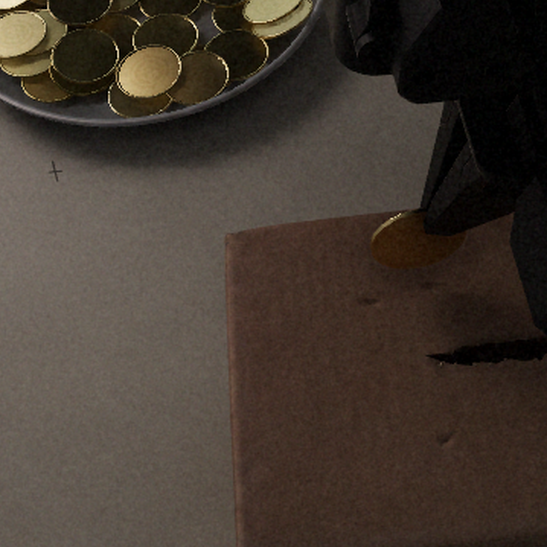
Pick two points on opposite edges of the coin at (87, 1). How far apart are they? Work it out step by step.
True size ~ 3.3 cm
Edges: (47, 1), (112, 1)
Size in pixels = 112 - 47 = 65 px
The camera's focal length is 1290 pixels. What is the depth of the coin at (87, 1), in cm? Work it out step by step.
Distance from the camera = focal length * true size / size in pixels = 1290 * 3.3 / 65 = 65.5 cm
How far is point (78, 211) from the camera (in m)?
0.61
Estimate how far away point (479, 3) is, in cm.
28.3
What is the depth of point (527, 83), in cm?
33.0
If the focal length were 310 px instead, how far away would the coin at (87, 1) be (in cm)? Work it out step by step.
Distance from the camera = focal length * true size / size in pixels = 310 * 3.3 / 65 = 15.7 cm
